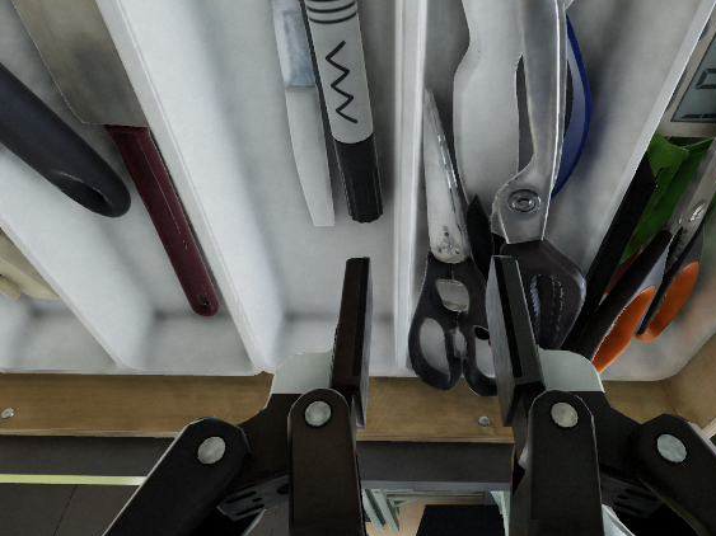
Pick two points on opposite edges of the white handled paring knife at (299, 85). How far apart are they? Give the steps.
Actual span ≈ 1.4 cm
Opposite edges: (285, 88), (315, 83)
Span in pixels = √((315 - 285)² + (88 - 83)²) = 30 px
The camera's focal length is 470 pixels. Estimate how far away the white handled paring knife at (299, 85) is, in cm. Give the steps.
Distance from the camera = focal length × actual span / span in pixels = 470 × 1.4 / 30 = 21.9 cm
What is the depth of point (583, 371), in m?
0.10
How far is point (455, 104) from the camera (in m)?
0.21
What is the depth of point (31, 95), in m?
0.19
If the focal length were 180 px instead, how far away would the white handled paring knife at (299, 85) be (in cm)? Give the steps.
Distance from the camera = focal length × actual span / span in pixels = 180 × 1.4 / 30 = 8.4 cm
